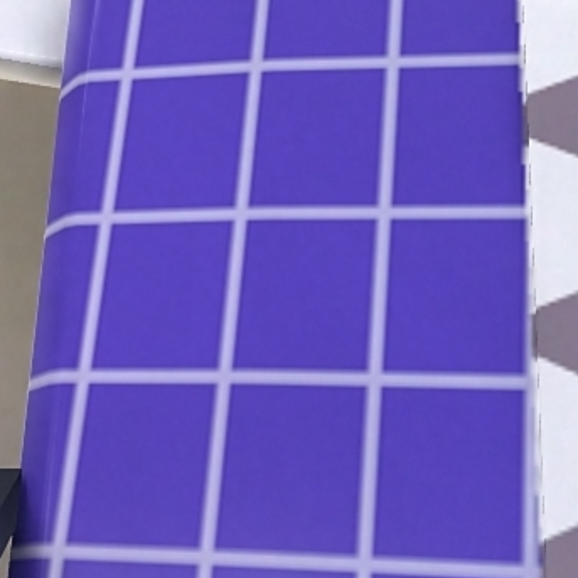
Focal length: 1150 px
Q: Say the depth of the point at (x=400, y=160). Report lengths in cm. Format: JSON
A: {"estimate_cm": 7.5}
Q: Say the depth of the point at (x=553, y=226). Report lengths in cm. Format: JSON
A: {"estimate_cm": 7.0}
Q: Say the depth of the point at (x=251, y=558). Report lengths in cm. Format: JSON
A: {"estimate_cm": 6.8}
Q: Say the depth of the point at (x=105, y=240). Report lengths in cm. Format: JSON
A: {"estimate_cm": 7.8}
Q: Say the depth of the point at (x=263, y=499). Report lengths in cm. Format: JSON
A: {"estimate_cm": 6.9}
